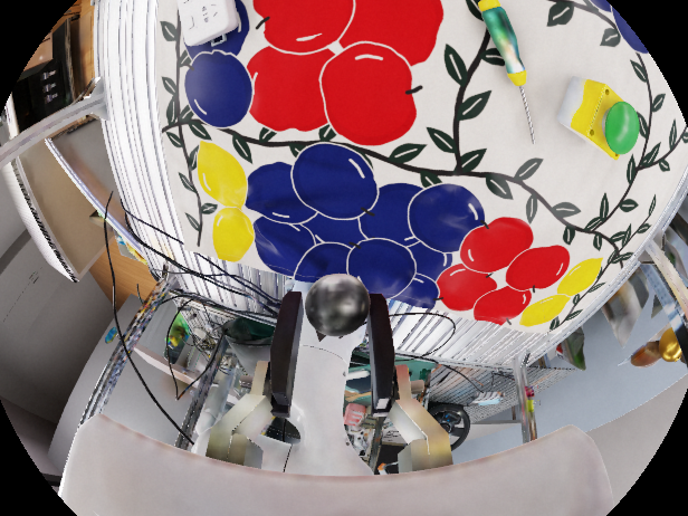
larger camera distance the spot at pixel (484,393) or the spot at pixel (261,168) ... The spot at pixel (484,393).
the white power strip at (220,7) distance from lens ... 16.2 cm.
the dark grey ball at (347,301) depth estimate ... 11.1 cm.
